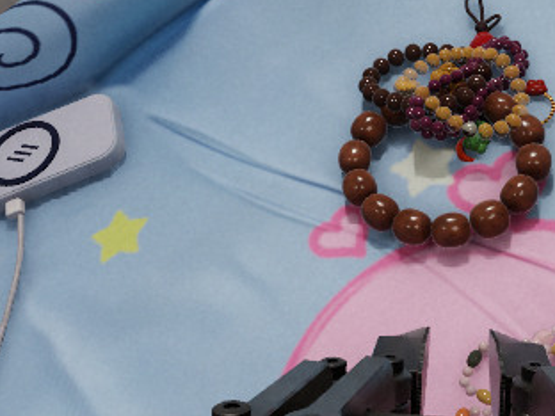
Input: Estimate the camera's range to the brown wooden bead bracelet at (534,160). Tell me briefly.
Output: The camera is 33 centimetres from the brown wooden bead bracelet at (534,160).
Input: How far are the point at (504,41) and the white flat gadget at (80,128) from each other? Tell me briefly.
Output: It comes to 24 centimetres.
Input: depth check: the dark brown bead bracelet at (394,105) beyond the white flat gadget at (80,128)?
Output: No
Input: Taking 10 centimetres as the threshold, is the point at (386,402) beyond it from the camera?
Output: Yes
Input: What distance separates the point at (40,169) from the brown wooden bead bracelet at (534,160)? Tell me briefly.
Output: My estimate is 26 centimetres.
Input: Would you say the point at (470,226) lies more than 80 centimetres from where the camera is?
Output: No
